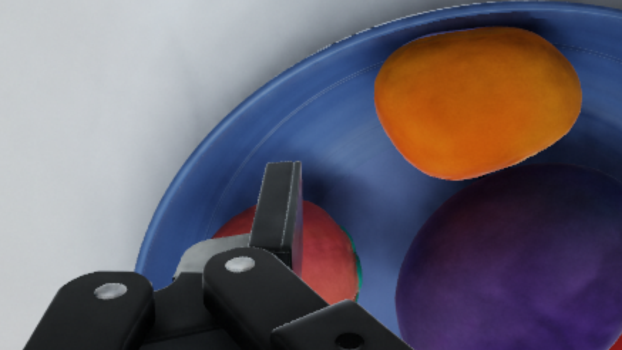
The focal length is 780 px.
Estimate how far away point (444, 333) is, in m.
0.230
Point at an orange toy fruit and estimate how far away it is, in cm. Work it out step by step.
Position in the image: (471, 130)
Edges: (384, 128), (572, 65)
Size in pixels = √((572 − 384)² + (128 − 65)²) = 198 px
Physical size ≈ 5.6 cm
Depth = focal length × physical size / size in pixels = 780 × 5.6 / 198 = 22.1 cm
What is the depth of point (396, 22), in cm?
22.0
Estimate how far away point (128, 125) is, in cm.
27.8
